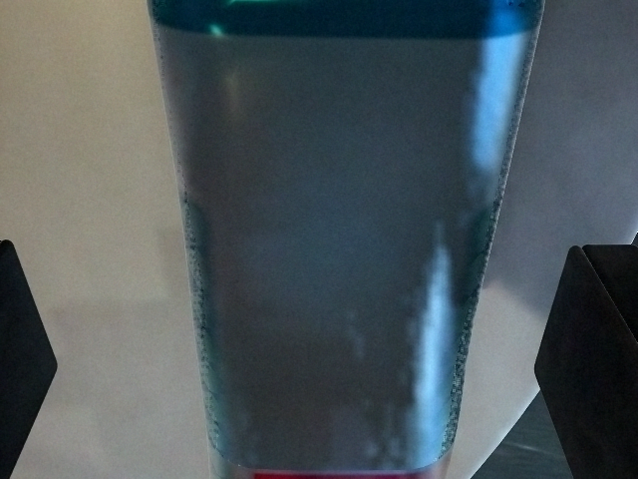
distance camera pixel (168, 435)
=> ~7.0 inches
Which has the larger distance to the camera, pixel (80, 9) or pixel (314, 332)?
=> pixel (80, 9)
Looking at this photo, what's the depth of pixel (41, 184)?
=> ~5.1 inches
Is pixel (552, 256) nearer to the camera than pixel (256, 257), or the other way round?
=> pixel (256, 257)
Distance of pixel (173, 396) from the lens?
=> ~6.6 inches
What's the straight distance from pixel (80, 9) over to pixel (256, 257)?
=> ~2.8 inches
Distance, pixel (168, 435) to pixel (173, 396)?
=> ~0.7 inches
